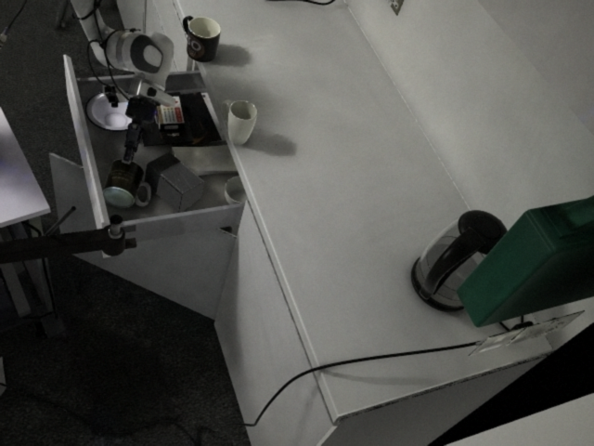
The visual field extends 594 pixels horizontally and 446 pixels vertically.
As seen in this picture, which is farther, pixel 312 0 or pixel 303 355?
pixel 312 0

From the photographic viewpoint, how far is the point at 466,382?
1381 millimetres

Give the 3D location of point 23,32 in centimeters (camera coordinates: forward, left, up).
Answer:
(292.6, 131.7, 91.9)

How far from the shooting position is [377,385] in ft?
4.206

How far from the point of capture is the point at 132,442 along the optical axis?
195.5 centimetres

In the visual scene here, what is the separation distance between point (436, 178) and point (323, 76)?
0.467 meters

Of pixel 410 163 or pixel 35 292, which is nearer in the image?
pixel 410 163

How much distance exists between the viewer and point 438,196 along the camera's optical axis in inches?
64.81

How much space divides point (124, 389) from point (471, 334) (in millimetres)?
1212

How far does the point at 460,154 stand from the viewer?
5.394 feet

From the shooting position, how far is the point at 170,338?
2.189 metres

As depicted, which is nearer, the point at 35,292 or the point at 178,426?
the point at 178,426

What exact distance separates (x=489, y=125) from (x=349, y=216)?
418 mm

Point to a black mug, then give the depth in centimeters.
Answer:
[209, 29], 175.0 centimeters

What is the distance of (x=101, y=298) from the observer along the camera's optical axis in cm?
221.9

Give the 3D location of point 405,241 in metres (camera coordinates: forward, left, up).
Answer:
(1.529, -0.272, -0.046)

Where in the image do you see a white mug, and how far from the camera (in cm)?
(240,123), 151.1 cm

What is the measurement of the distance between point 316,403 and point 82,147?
0.911 m

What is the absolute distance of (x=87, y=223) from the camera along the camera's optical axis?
195.9cm
